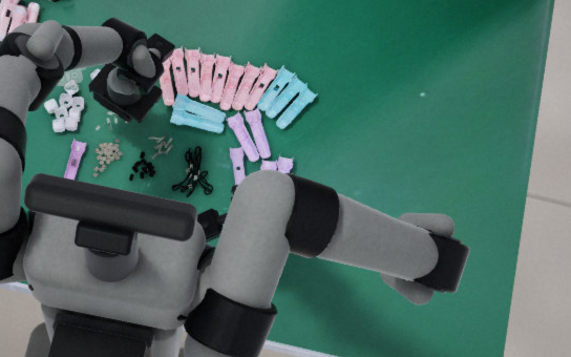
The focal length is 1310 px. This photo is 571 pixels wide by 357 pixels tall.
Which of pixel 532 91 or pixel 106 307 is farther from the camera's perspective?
pixel 532 91

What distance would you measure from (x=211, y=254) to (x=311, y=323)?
0.58 meters

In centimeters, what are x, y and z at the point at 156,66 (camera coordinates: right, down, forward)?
(-19.3, -16.8, 196.9)

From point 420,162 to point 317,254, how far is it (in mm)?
724

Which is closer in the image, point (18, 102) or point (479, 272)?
point (18, 102)

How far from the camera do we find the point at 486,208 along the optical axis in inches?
86.27

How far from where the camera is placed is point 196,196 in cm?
215.0

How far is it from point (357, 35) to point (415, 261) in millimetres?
779

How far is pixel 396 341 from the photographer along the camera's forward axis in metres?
2.09

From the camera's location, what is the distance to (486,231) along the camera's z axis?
2.18m

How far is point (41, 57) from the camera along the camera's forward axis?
1656mm

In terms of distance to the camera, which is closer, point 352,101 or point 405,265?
point 405,265

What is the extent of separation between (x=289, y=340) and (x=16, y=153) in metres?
0.75

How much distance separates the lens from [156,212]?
1357mm

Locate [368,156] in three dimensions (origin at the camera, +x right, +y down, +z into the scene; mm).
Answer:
(140, -36, 2205)

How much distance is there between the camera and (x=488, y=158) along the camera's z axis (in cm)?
222.6

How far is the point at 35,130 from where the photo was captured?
2.17 meters
